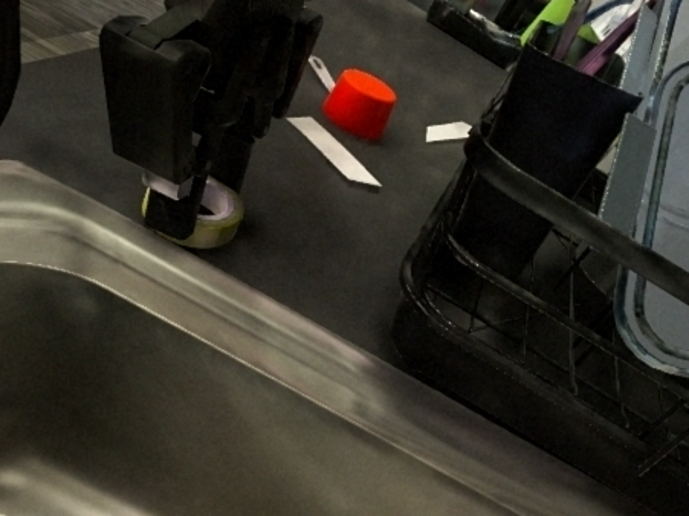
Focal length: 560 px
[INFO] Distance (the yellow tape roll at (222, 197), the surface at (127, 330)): 83 millimeters.
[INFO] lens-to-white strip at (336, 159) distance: 409 millimeters.
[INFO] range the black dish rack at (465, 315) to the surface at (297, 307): 94 millimeters.
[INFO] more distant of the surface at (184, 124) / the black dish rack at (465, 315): The black dish rack at (465, 315).
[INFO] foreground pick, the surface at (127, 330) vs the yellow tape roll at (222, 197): The surface at (127, 330).
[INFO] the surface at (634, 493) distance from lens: 250 millimeters.
